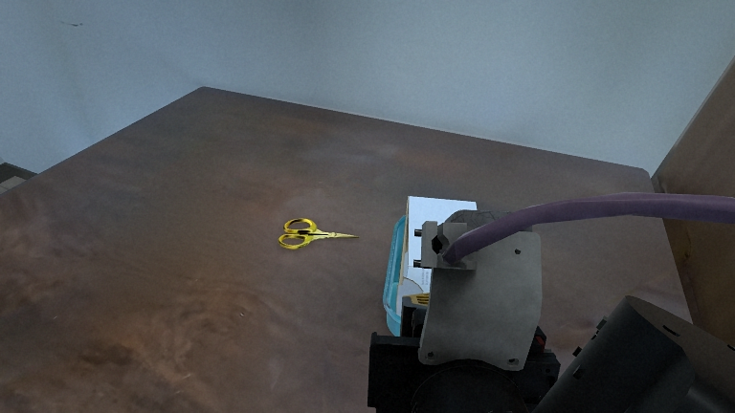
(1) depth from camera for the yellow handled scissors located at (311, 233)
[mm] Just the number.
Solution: 436
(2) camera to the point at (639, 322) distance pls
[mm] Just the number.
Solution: 77
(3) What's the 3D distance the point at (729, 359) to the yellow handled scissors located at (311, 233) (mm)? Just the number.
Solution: 392
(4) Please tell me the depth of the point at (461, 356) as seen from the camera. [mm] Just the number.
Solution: 164
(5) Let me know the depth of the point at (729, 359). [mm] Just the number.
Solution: 77
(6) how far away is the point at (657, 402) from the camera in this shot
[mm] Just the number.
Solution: 61
